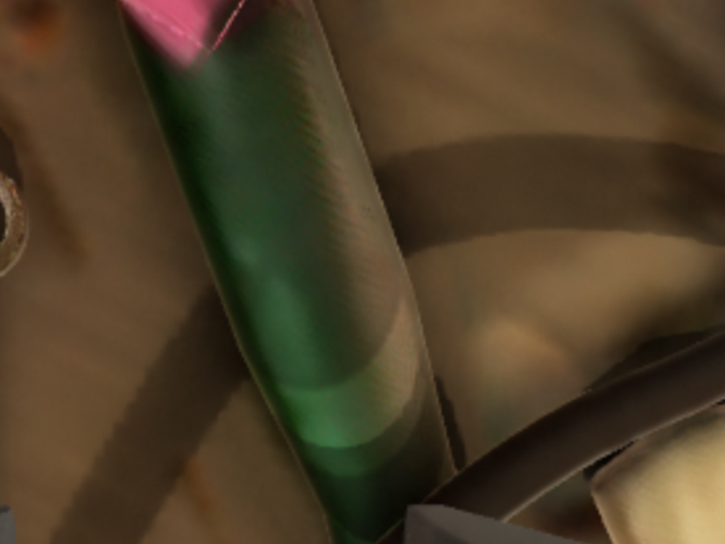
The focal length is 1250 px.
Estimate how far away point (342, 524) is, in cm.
12.8
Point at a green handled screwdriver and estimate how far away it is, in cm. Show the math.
Location: (266, 166)
Endpoints: (218, 290), (391, 230)
Apparent size = sqrt((391 - 218)^2 + (290 - 230)^2) = 183 px
Real size: about 1.9 cm
Depth = focal length * real size / apparent size = 1250 * 1.9 / 183 = 13.0 cm
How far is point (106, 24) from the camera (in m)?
0.14
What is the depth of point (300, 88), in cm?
12.4
